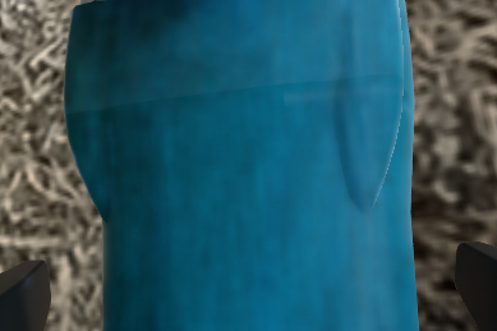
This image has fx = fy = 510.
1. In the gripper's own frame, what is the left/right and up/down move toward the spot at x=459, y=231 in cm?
right by 5 cm and up by 0 cm
